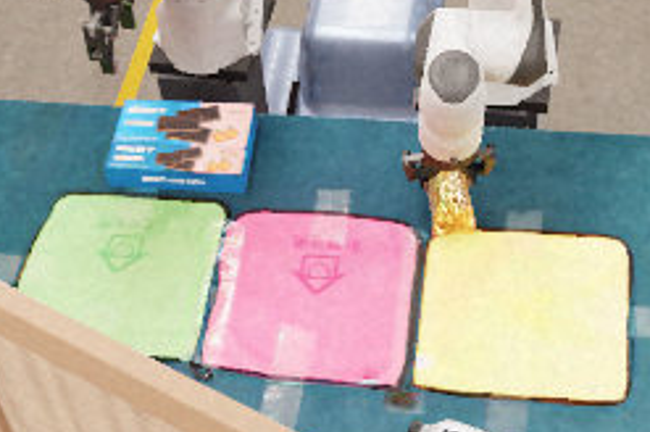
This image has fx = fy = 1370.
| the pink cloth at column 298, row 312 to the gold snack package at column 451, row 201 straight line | 0.28 m |
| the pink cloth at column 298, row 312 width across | 0.29 m |
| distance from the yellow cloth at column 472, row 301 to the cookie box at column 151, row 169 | 0.54 m |
